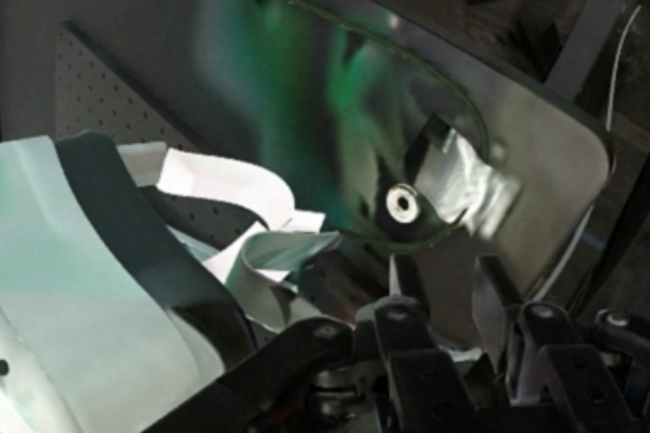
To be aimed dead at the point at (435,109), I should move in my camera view up.
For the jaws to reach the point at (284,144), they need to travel eight centimetres left, two centimetres up and seventeen centimetres forward.
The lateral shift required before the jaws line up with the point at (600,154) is eight centimetres right.
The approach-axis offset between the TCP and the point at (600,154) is six centimetres.
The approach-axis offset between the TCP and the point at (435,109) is eleven centimetres.
